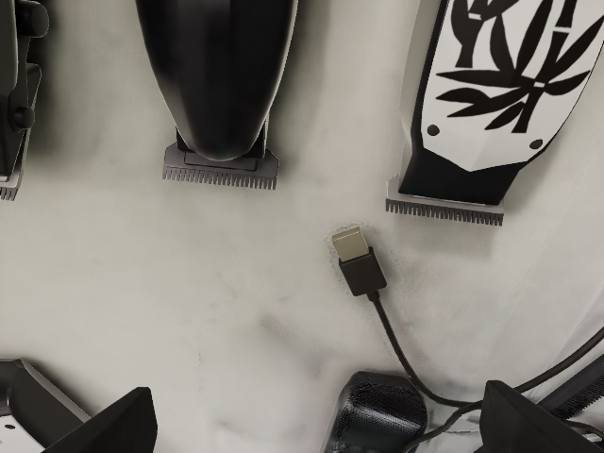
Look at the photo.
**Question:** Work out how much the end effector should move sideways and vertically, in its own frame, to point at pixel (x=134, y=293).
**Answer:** 8.3cm left; 3.2cm down

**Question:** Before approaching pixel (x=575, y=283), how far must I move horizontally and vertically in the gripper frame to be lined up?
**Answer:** 11.1cm right; 2.3cm down

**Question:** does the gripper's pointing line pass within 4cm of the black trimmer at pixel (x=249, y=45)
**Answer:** no

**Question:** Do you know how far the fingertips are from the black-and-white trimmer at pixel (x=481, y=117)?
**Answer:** 8.6cm

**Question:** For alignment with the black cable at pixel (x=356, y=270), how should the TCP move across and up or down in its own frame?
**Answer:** 1.6cm right; 1.3cm down

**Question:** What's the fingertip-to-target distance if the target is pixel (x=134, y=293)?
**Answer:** 13.2cm

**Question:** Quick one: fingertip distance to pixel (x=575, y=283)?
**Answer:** 15.0cm

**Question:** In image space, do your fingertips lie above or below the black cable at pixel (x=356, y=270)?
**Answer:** below

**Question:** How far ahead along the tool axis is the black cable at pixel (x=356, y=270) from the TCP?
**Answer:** 8.7cm

